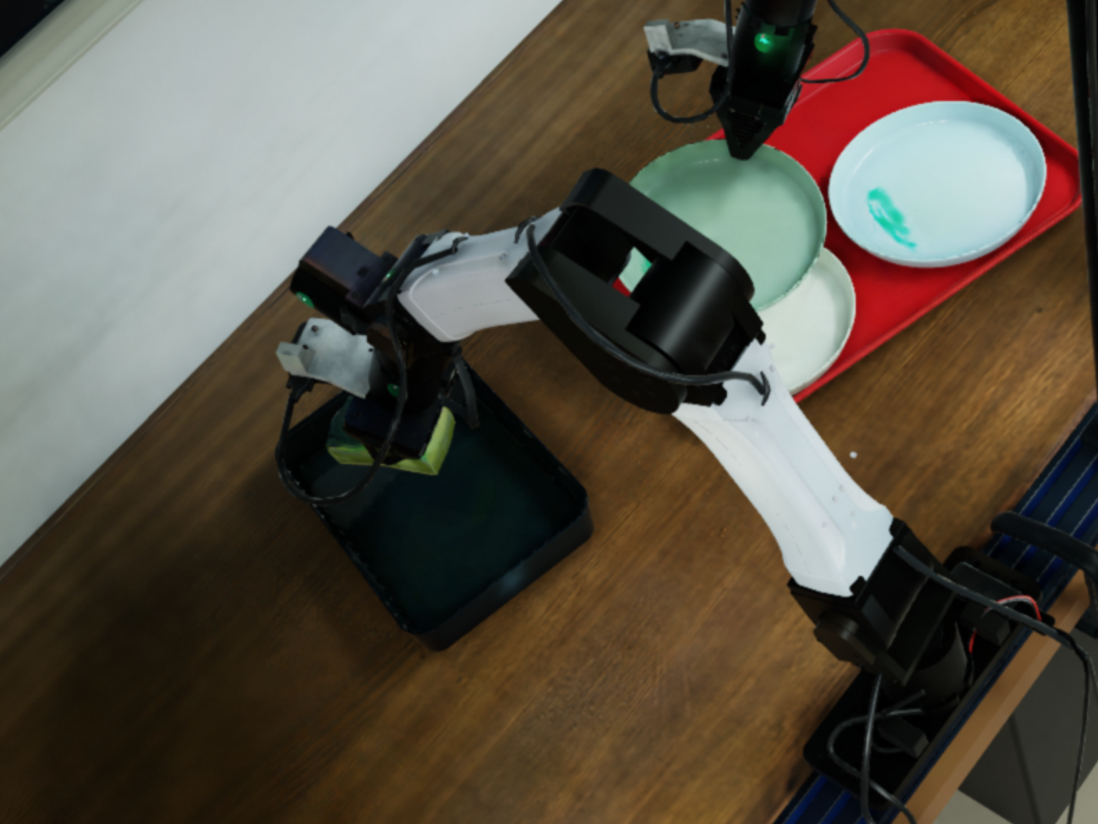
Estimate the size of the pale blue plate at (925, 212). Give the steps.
True size ≈ 18.3 cm
Edge pixels: (829, 184), (1045, 184)
Size in pixels = 1045 − 829 = 216 px
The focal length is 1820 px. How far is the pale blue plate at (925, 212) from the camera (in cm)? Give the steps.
Depth = focal length × true size ÷ size in pixels = 1820 × 18.3 ÷ 216 = 154.2 cm
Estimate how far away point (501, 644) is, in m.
1.444
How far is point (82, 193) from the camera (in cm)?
158.6
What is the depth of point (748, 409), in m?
1.090
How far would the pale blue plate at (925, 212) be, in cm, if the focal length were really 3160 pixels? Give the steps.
Depth = focal length × true size ÷ size in pixels = 3160 × 18.3 ÷ 216 = 267.7 cm
